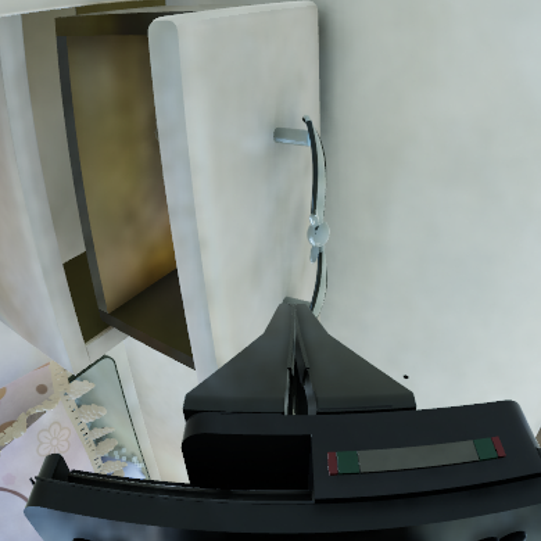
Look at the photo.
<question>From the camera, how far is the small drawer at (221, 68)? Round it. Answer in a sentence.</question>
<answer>The camera's distance to the small drawer at (221, 68) comes out to 16 centimeters.</answer>
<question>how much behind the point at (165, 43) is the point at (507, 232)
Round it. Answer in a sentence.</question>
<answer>The range offset of the point at (507, 232) beyond the point at (165, 43) is 10 centimeters.</answer>
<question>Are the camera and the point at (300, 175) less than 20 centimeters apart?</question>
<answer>no</answer>
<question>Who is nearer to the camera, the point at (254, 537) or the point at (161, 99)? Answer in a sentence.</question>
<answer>Looking at the point at (254, 537) and the point at (161, 99), the camera sits closer to the point at (254, 537).</answer>
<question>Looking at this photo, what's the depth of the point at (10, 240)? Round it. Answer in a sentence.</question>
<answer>Measured from the camera, the point at (10, 240) is 27 centimeters away.</answer>
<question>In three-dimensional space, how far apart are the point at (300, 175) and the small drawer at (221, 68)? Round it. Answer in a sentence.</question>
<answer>The direct distance between the point at (300, 175) and the small drawer at (221, 68) works out to 9 centimeters.</answer>
